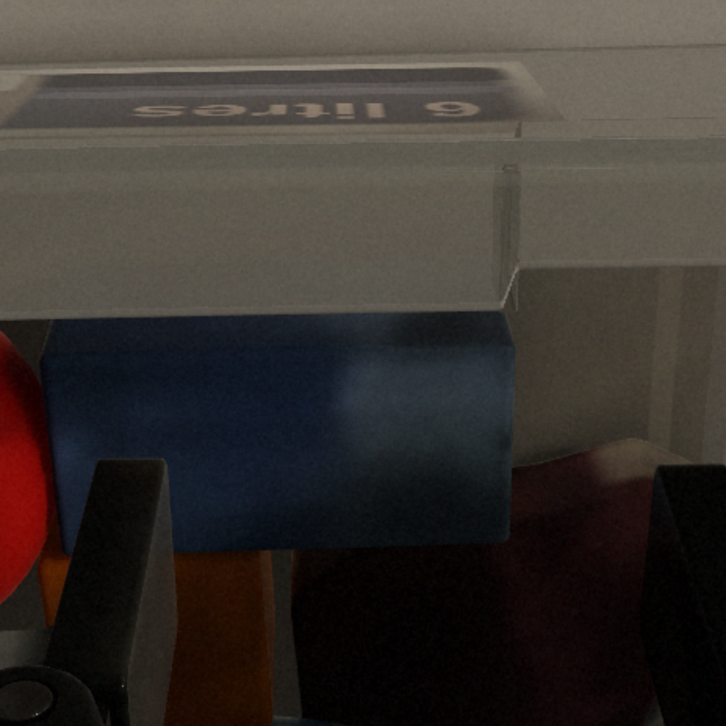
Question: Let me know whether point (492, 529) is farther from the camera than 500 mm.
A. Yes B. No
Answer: B.

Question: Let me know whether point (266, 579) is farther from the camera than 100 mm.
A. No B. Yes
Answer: B.

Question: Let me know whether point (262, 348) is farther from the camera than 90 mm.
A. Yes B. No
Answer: A.

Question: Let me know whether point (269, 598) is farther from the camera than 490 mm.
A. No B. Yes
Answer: A.

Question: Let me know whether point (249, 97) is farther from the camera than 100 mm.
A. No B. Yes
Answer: B.

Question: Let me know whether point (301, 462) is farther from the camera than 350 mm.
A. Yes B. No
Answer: B.

